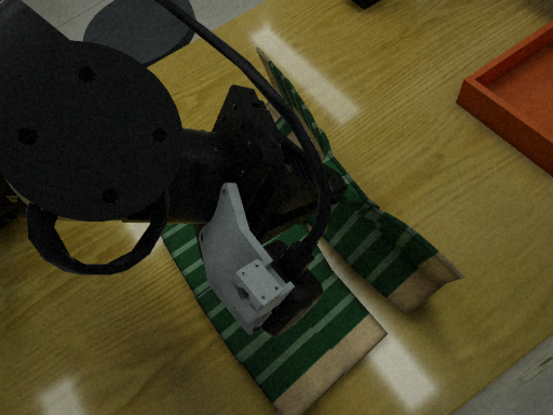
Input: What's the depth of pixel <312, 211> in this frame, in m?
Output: 0.285
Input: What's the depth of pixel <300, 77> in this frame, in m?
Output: 0.546
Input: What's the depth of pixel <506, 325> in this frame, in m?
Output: 0.366
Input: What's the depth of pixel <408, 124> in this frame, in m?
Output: 0.483
